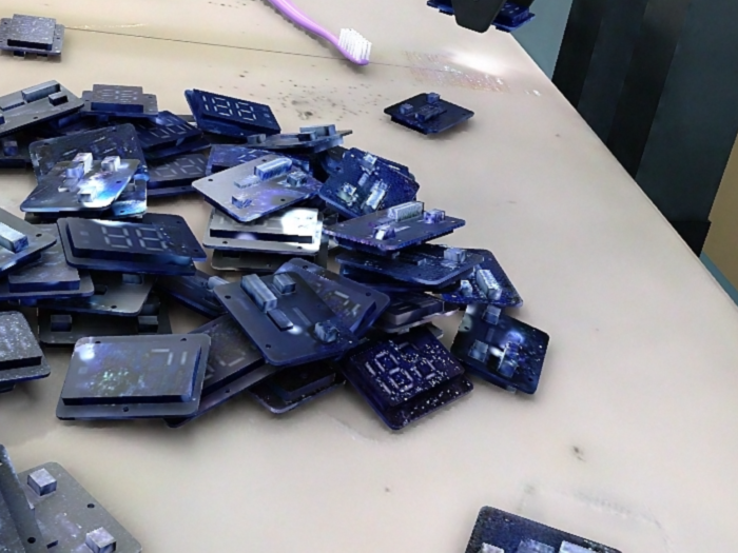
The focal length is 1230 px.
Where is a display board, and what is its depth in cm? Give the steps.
Position in the image: (305, 238)
Edge pixels: (207, 224), (321, 232)
Size in the image = sqrt((321 - 207)^2 + (232 - 224)^2) = 114 px
Actual size: about 4.3 cm
Depth = focal length * actual size / size in the image = 1230 * 4.3 / 114 = 46.4 cm
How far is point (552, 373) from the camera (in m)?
0.450
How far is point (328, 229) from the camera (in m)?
0.438
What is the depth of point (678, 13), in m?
0.827
